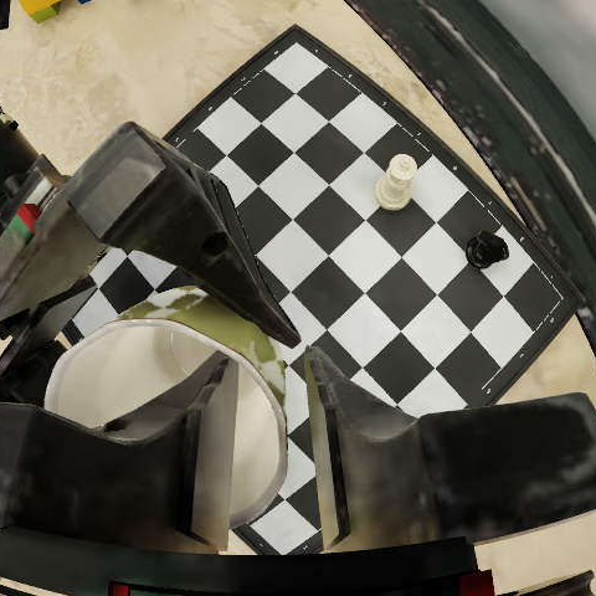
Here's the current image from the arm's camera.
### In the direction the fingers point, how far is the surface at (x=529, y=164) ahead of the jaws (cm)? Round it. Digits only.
18

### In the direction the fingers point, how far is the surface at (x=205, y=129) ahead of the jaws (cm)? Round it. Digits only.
21

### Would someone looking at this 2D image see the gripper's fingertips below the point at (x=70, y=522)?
no

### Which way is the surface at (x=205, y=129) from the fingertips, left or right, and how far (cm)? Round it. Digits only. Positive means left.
5

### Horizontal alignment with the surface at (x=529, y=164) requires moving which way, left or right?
right

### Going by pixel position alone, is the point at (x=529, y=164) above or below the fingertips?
above

